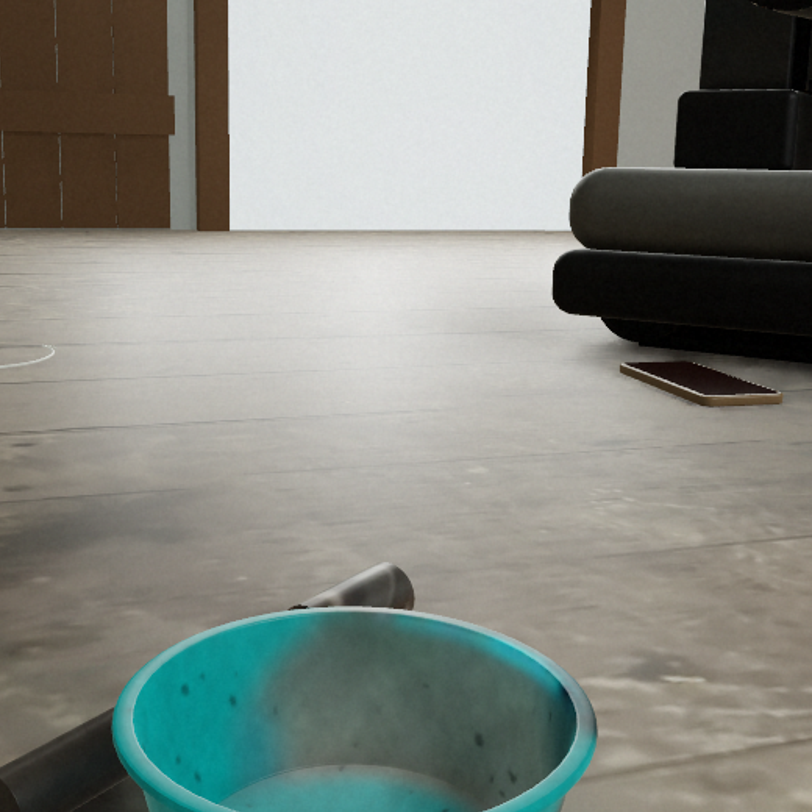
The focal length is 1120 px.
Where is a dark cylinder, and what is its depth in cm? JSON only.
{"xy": [52, 784], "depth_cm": 31.8}
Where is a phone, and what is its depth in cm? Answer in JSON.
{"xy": [694, 388], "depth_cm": 94.6}
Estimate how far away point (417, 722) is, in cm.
35.5
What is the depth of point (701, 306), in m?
1.09
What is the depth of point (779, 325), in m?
1.06
